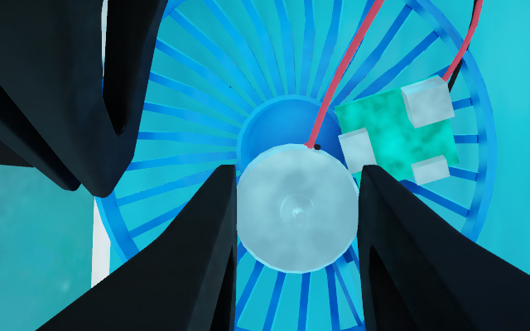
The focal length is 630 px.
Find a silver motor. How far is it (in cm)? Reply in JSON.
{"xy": [310, 221], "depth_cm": 11.5}
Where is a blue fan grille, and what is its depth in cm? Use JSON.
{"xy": [293, 123], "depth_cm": 16.3}
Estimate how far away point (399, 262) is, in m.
0.084
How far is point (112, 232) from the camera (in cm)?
13.9
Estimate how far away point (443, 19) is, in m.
0.125
